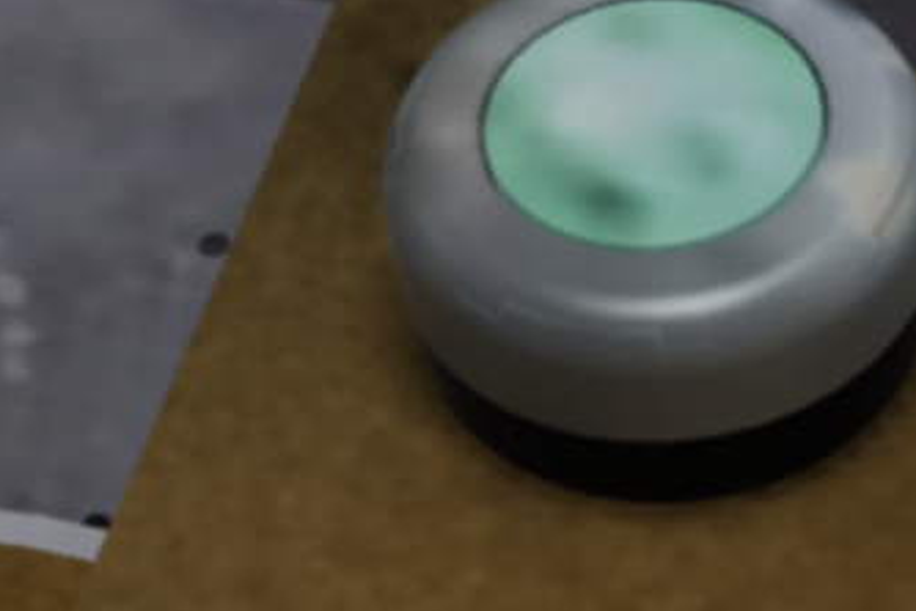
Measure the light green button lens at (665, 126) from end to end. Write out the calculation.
Real span ≈ 4.4 cm
Endpoints: (484, 126), (821, 126)
Span in the image = 821 - 484 = 337 px
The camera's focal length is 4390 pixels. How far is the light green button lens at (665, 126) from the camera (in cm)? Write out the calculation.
Depth = focal length · real span / span in the image = 4390 · 4.4 / 337 = 57.3 cm
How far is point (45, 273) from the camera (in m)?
1.176
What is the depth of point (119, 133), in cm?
120.9
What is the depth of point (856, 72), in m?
0.571
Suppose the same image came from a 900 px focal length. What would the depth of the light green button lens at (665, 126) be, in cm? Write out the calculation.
Depth = focal length · real span / span in the image = 900 · 4.4 / 337 = 11.8 cm
